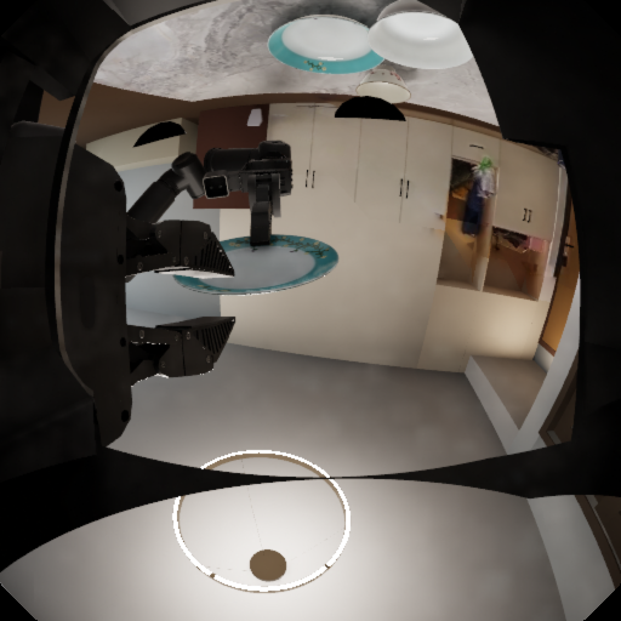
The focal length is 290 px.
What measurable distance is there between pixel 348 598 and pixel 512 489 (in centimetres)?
155.9

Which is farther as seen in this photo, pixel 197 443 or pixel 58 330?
pixel 197 443

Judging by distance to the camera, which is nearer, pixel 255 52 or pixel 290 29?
pixel 290 29

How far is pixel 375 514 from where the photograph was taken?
1.31 m

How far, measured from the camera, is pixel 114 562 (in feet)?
2.54

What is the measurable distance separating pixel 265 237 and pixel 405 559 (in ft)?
5.32

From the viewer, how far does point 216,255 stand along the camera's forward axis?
17.4 centimetres

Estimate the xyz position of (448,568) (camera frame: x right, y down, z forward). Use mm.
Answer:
(714, 1336, 920)

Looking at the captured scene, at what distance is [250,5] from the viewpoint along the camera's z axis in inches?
9.45

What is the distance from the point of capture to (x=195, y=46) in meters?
0.34

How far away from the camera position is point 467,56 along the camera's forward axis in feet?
0.82

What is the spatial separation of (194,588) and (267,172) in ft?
5.36

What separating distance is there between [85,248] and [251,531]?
1641 mm

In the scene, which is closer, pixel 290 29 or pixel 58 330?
pixel 58 330

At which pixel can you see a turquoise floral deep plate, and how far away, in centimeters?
[298,44], 35.9 centimeters

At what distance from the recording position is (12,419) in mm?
11

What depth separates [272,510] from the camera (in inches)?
51.87

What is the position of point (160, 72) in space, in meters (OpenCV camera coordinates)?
(-0.338, -0.537, 0.418)
